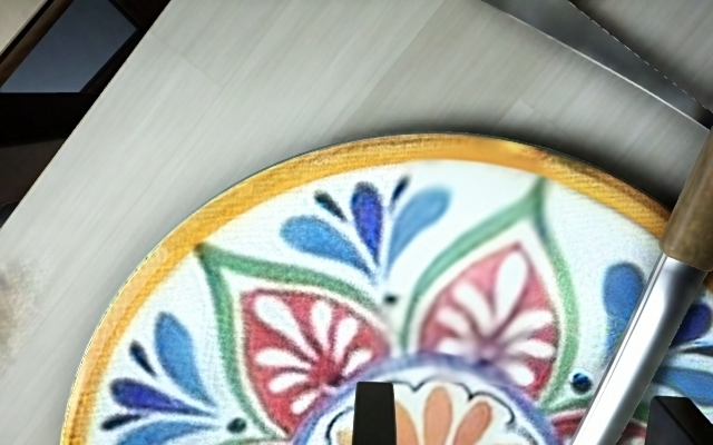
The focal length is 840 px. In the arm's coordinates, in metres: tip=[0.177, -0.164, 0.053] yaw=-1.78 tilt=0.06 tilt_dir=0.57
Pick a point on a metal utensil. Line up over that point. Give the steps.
Metal utensil: pixel (574, 33)
Going straight down, the gripper lands at: (462, 280)
Error right in the image ≈ 0.031 m
Error up in the image ≈ 0.086 m
Image right, in the arm's axes = (cos(yaw), sin(yaw)) = (cos(-1.78), sin(-1.78)) = (-0.208, -0.978)
Image up, in the arm's axes = (-sin(yaw), cos(yaw)) = (0.978, -0.208)
Move = error right × image right + error up × image up = 0.031 × (-0.208, -0.978) + 0.086 × (0.978, -0.208) = (0.078, -0.048) m
Target = tip + move = (0.177, -0.164) + (0.078, -0.048) = (0.255, -0.212) m
Distance to move = √(0.078² + (-0.048)²) = 0.092 m
Lined up before the move (within 0.02 m)? 0.092 ≥ 0.02, so no
